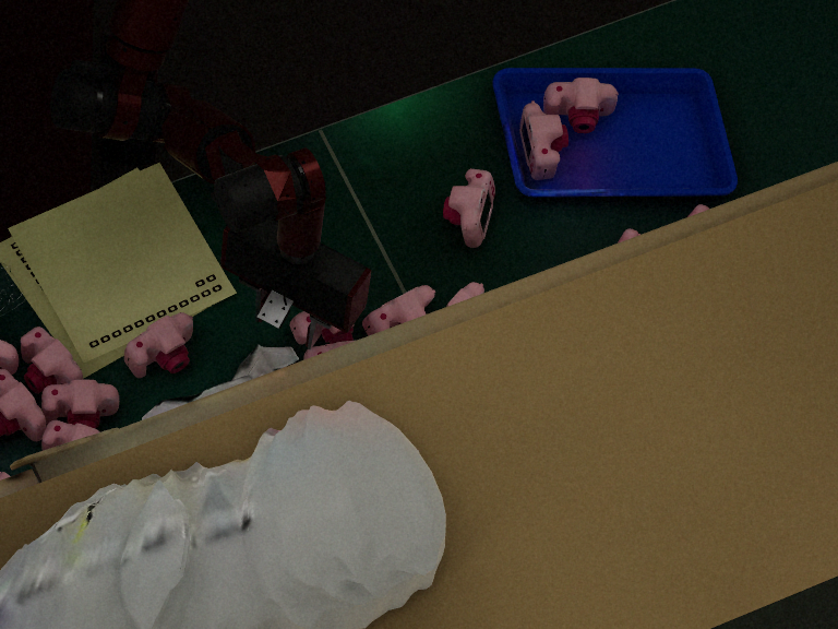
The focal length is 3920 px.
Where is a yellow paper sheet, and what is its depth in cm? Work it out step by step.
Pixel: (88, 252)
Edge pixels: (47, 296), (196, 226)
Size in the image = √((196 − 47)² + (296 − 226)²) = 165 px
True size ≈ 19.1 cm
Distance from the camera = focal length × true size ÷ size in the image = 3920 × 19.1 ÷ 165 = 453.8 cm
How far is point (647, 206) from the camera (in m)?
4.567
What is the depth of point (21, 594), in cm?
362.7
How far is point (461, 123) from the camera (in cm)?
458.5
